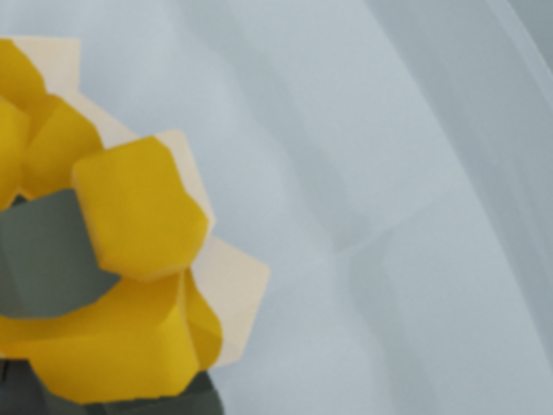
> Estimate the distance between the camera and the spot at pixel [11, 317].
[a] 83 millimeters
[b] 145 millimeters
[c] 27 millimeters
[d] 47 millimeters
[a] 83 millimeters
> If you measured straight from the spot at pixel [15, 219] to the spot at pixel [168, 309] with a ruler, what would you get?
11 millimeters
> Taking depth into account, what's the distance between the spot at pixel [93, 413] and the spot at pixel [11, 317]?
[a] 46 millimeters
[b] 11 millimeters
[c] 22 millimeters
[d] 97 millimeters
[b] 11 millimeters
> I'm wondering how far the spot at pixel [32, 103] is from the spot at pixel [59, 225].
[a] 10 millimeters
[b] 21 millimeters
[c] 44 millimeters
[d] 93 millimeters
[a] 10 millimeters
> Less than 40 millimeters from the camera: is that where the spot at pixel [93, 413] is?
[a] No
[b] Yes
[a] No
